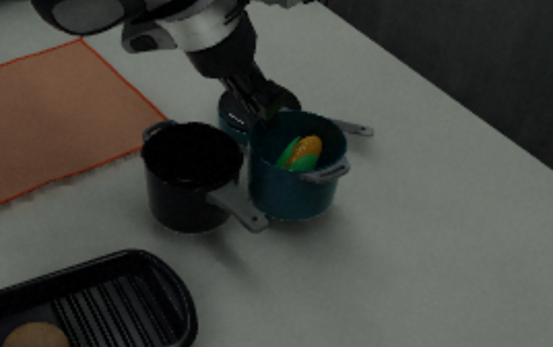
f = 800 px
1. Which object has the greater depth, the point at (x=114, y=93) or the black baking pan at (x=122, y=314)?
point at (x=114, y=93)
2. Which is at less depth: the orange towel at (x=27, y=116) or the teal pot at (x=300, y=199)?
teal pot
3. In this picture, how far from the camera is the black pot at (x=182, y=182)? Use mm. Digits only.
1002
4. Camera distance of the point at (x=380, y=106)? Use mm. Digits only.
1163
